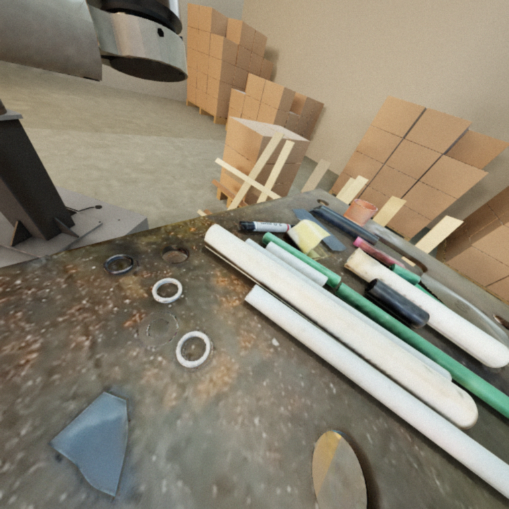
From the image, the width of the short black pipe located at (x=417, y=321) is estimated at 0.027 m.
